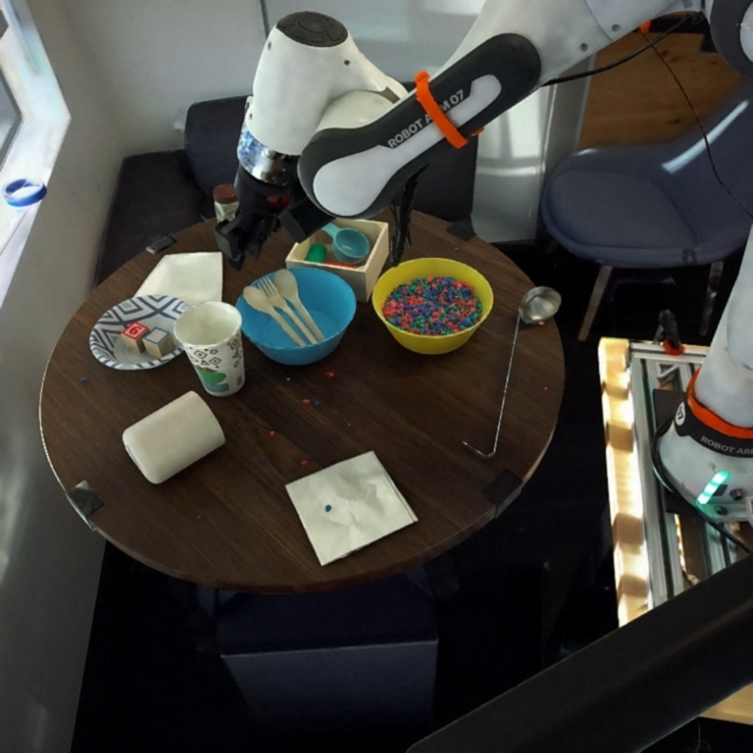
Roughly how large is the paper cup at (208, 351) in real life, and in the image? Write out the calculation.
Real span: about 12.9 cm
Edges: (206, 302), (211, 393)
Span in the image = sqrt((211 - 206)^2 + (393 - 302)^2) = 91 px
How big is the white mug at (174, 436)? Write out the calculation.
Real span: about 12.0 cm
Edges: (134, 462), (212, 413)
Span in the image = sqrt((212 - 134)^2 + (462 - 413)^2) = 92 px
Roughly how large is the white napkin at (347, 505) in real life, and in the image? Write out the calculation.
Real span: about 12.1 cm
Edges: (303, 525), (395, 484)
Span in the image = sqrt((395 - 303)^2 + (525 - 484)^2) = 101 px
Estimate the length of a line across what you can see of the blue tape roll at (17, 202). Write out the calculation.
Real span: about 9.4 cm
Edges: (4, 196), (44, 185)
Span in the image = sqrt((44 - 4)^2 + (196 - 185)^2) = 41 px
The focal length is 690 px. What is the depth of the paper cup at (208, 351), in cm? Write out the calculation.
Distance from the camera = focal length * real span / span in the image = 690 * 12.9 / 91 = 97.8 cm
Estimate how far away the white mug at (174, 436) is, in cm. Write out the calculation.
Distance from the camera = focal length * real span / span in the image = 690 * 12.0 / 92 = 90.0 cm
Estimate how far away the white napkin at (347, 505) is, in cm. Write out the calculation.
Distance from the camera = focal length * real span / span in the image = 690 * 12.1 / 101 = 82.7 cm
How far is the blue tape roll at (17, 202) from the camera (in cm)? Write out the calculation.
Distance from the camera = focal length * real span / span in the image = 690 * 9.4 / 41 = 158.2 cm
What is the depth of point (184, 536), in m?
0.831
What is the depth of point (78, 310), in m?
1.113
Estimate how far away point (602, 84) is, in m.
2.400
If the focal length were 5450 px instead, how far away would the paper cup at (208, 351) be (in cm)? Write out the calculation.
Distance from the camera = focal length * real span / span in the image = 5450 * 12.9 / 91 = 772.6 cm
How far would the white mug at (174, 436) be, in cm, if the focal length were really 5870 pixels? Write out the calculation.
Distance from the camera = focal length * real span / span in the image = 5870 * 12.0 / 92 = 765.7 cm
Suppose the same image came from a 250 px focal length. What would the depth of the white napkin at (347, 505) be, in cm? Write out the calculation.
Distance from the camera = focal length * real span / span in the image = 250 * 12.1 / 101 = 30.0 cm
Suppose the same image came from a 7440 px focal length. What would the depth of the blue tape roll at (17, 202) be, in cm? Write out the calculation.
Distance from the camera = focal length * real span / span in the image = 7440 * 9.4 / 41 = 1705.8 cm
